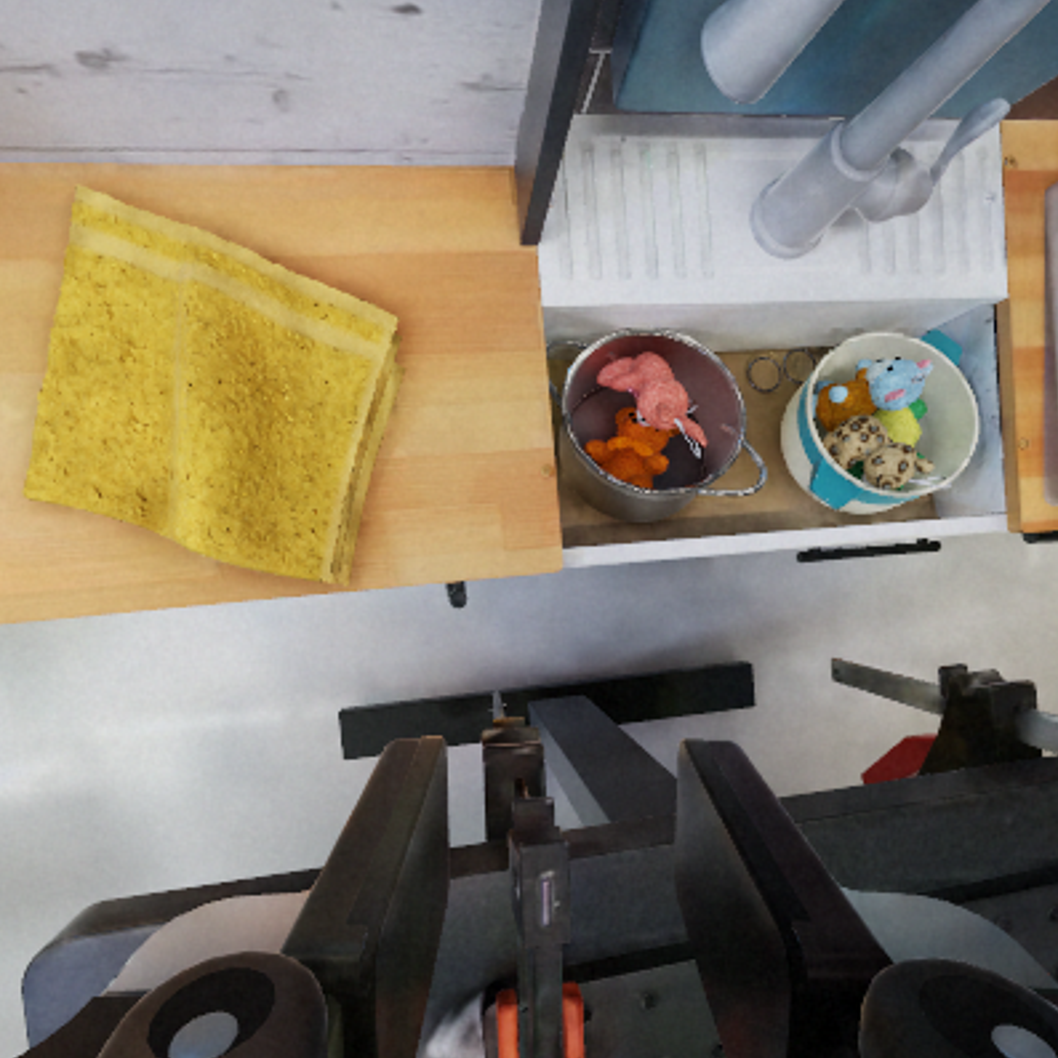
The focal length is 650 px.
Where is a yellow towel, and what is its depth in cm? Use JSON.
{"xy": [182, 430], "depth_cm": 33.6}
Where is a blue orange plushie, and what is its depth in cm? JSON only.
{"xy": [899, 379], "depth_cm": 45.0}
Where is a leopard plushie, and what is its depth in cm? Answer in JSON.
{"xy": [862, 443], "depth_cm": 46.0}
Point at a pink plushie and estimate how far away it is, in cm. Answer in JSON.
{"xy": [651, 390], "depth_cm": 43.6}
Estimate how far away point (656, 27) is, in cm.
29.0
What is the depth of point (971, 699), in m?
0.35
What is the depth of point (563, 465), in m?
0.48
